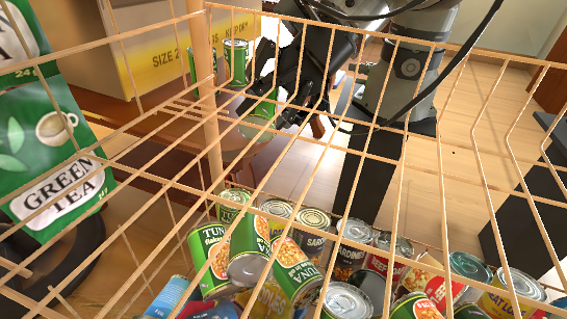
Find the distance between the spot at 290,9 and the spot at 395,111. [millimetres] approx. 304 mm
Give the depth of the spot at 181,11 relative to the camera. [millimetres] approx. 594 mm
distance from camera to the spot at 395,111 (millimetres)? approx. 591 mm
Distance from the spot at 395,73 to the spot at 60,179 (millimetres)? approx. 551 mm
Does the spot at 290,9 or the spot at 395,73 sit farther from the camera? the spot at 395,73
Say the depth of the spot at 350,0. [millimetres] approx. 345 mm
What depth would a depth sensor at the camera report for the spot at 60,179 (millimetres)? approx. 212 mm
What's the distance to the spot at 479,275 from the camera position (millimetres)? approx. 349 mm
